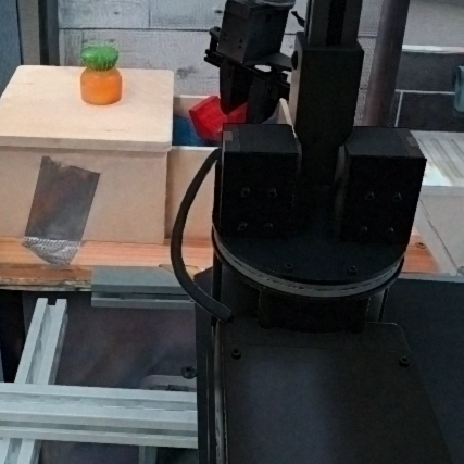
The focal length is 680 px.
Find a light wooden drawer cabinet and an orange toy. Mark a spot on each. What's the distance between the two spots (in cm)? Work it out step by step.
Light wooden drawer cabinet: at (76, 162), depth ~ 54.5 cm
Orange toy: at (99, 89), depth ~ 57.0 cm
Gap in the image plane ~ 6.3 cm
Depth gap = 57.0 - 54.5 = 2.5 cm
Total distance = sqrt(gap in the image plane**2 + depth gap**2) = sqrt(6.3**2 + 2.5**2) = 6.8 cm
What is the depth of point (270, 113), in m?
0.570
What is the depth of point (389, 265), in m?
0.310
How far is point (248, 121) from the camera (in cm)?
56.0
